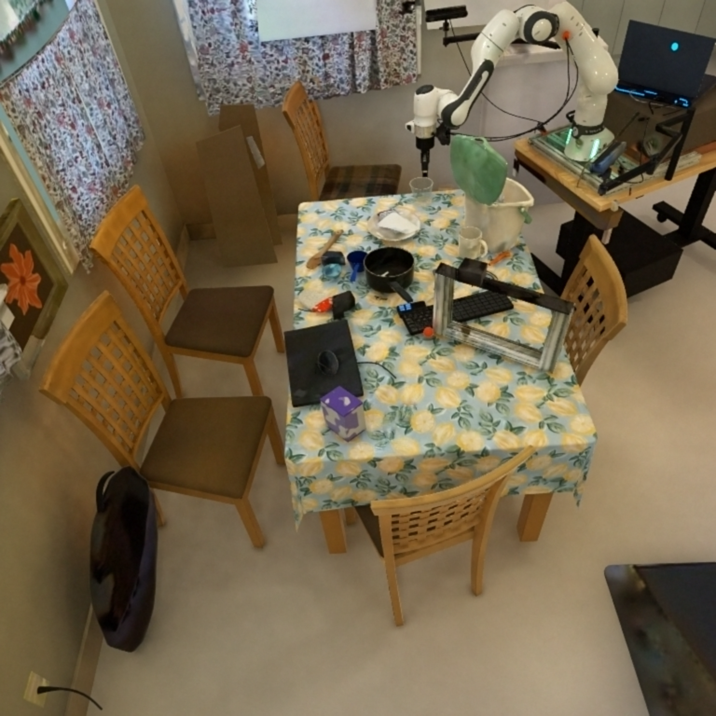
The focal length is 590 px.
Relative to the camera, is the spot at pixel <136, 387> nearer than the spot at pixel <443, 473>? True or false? False
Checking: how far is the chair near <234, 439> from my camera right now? 7.0 feet
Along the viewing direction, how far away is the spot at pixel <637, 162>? 8.2 feet
